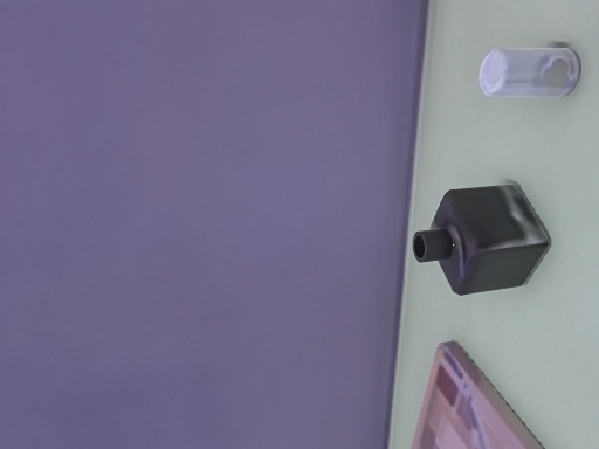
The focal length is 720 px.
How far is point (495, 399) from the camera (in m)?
0.294
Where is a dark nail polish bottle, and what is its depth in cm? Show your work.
Pixel: (489, 229)
Edge pixels: (441, 201), (527, 276)
Span in the image = √((527 - 441)² + (276 - 201)²) = 114 px
True span ≈ 4.2 cm
Distance = focal length × true span / span in the image = 720 × 4.2 / 114 = 26.5 cm
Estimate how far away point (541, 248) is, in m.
0.257
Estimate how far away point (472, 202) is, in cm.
25.9
